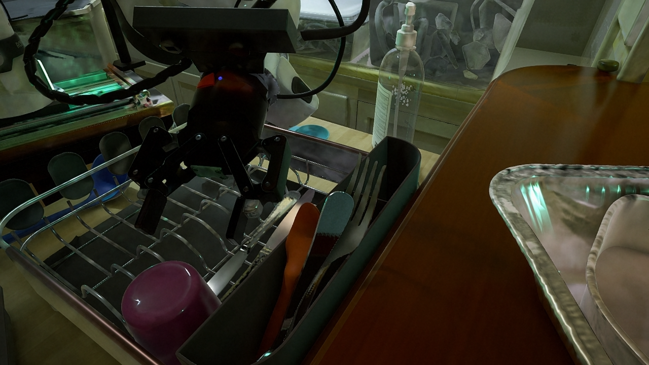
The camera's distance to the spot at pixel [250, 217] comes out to 313 mm.
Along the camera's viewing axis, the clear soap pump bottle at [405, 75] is 539 mm out.
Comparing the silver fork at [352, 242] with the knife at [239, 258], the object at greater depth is the knife.
